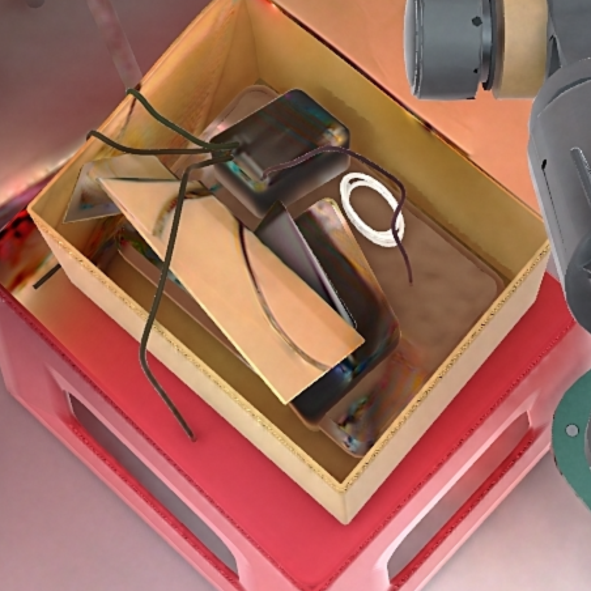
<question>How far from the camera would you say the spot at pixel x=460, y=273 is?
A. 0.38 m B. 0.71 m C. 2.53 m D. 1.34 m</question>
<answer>D. 1.34 m</answer>
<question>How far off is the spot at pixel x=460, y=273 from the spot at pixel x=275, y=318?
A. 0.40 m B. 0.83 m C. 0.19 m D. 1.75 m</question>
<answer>C. 0.19 m</answer>
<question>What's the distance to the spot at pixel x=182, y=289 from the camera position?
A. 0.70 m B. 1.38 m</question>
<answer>B. 1.38 m</answer>
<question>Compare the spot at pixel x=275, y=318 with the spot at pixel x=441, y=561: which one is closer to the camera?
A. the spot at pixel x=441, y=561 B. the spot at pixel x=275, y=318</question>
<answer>B. the spot at pixel x=275, y=318</answer>
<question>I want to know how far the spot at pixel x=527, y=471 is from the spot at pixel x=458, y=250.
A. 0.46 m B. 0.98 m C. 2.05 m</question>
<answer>A. 0.46 m</answer>
